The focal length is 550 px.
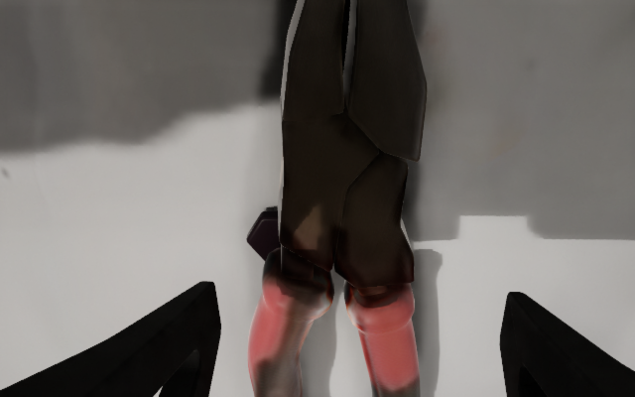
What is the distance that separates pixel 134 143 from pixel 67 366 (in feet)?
0.235

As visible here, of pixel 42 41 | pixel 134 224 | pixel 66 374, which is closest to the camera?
pixel 66 374

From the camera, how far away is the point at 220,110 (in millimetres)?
128

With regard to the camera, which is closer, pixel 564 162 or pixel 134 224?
pixel 564 162

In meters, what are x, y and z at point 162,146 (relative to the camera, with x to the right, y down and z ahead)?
(-0.038, -0.013, 0.136)

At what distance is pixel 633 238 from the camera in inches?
5.59

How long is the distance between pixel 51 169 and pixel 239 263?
0.056 metres

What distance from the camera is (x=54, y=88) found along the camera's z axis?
0.128 m

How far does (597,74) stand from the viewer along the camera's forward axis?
4.53 inches

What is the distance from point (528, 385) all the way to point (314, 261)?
53mm

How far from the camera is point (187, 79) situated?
124 millimetres

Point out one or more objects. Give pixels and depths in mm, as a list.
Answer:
- red handled pliers [356, 227]: 125 mm

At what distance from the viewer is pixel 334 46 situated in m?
0.099

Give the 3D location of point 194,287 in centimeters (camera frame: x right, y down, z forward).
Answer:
(-2.5, 1.8, 11.0)

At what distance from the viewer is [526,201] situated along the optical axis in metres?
0.137

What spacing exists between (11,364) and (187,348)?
0.462ft

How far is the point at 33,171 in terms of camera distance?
0.144 metres

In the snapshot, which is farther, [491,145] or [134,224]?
[134,224]
